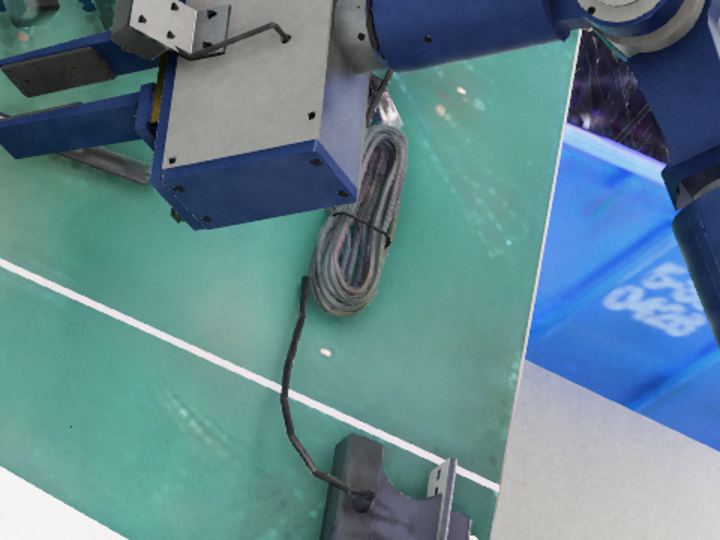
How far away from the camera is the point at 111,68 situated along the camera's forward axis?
44.85 inches

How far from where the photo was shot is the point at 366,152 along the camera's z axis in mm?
1254

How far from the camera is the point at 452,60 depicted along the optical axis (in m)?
1.049

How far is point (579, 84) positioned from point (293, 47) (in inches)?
32.76

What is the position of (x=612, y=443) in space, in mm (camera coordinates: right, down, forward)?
(190, 130, 1776)

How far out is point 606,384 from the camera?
1.959 meters

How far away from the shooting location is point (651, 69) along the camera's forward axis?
103.7 centimetres

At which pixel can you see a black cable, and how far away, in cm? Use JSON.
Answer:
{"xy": [308, 462], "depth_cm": 111.9}

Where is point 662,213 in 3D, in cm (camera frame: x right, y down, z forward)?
(22.3, -4.2, 174.5)

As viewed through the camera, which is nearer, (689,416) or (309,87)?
(309,87)

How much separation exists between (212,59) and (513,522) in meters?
0.708

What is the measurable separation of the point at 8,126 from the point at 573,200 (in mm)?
703

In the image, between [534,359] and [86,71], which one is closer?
[86,71]

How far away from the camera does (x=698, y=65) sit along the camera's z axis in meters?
1.028

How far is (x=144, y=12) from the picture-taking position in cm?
106.6

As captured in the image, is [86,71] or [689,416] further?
[689,416]

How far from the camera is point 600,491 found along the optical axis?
1.751m

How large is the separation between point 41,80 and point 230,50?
0.124 metres
